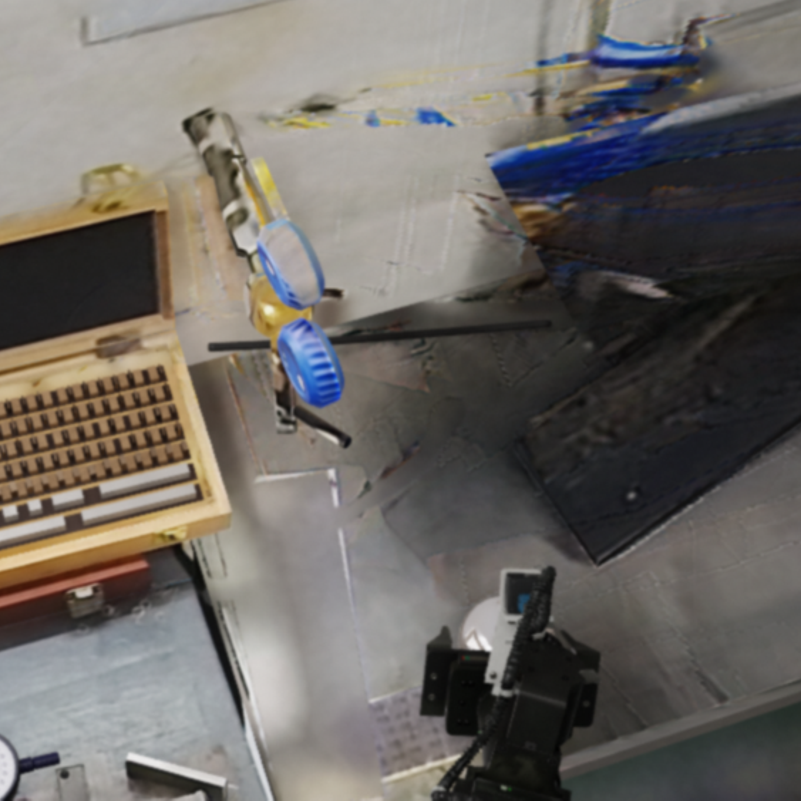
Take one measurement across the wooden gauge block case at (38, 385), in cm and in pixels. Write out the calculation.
True size ≈ 29.7 cm
Endpoints: (4, 214), (76, 568)
Apparent size = sqrt((76 - 4)^2 + (568 - 214)^2) = 361 px
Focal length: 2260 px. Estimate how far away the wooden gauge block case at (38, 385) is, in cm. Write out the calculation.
Depth = focal length * true size / apparent size = 2260 * 29.7 / 361 = 185.9 cm
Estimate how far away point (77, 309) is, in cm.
189.2
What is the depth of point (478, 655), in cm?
180.1
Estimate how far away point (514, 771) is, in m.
1.680
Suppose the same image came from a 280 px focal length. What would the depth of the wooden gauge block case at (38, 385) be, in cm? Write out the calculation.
Depth = focal length * true size / apparent size = 280 * 29.7 / 361 = 23.0 cm
